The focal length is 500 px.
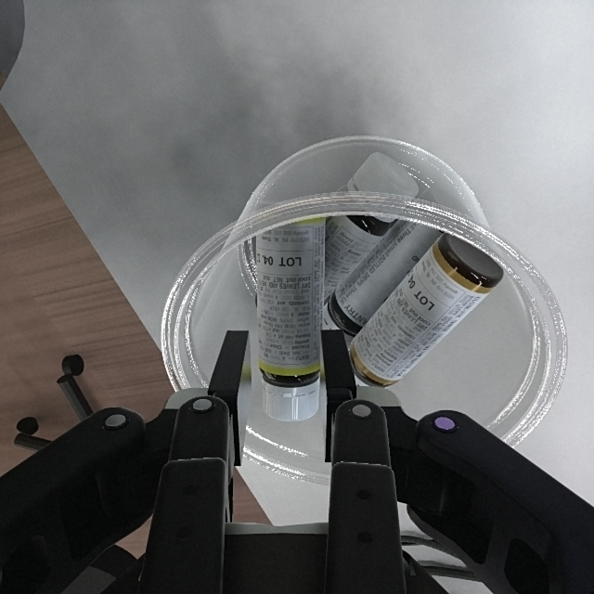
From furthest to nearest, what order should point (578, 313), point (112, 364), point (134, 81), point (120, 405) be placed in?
point (120, 405) → point (112, 364) → point (578, 313) → point (134, 81)

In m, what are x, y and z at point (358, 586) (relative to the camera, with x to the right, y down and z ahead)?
(0.009, 0.042, 0.072)

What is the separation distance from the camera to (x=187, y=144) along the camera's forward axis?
0.190m

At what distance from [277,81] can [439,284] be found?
0.288 ft

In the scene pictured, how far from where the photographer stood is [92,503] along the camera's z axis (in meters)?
0.119

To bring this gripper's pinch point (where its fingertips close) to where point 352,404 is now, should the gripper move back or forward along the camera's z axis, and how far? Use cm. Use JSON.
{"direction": "back", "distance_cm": 4.4}

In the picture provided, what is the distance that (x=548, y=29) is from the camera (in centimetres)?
15.3

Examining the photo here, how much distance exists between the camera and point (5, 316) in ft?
4.232

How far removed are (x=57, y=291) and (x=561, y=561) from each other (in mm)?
1296

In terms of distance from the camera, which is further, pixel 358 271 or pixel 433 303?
pixel 358 271

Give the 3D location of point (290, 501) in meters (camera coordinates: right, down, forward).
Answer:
(-0.004, 0.133, 0.328)

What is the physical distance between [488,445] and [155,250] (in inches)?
6.41

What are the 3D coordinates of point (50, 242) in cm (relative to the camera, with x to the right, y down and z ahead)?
(-55.3, -12.2, 113.0)

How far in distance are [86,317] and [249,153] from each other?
1.186 metres

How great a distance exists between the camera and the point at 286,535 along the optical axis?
3.47 inches

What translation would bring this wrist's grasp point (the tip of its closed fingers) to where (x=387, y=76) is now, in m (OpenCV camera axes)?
(0.034, -0.094, 0.004)

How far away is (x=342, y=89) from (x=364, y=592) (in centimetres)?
15.1

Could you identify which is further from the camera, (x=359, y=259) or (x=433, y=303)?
(x=359, y=259)

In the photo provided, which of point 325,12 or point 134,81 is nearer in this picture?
point 325,12

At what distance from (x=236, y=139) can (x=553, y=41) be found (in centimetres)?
10.8

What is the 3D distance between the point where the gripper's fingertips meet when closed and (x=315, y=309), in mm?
21

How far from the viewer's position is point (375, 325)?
7.10 inches

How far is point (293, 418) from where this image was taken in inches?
7.06

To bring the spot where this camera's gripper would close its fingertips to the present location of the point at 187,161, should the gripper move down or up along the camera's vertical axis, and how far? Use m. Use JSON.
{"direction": "up", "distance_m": 0.073}

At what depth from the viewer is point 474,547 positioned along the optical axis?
0.109m

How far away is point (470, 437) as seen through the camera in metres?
0.108

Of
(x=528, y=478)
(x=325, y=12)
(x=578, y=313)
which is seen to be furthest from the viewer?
(x=578, y=313)
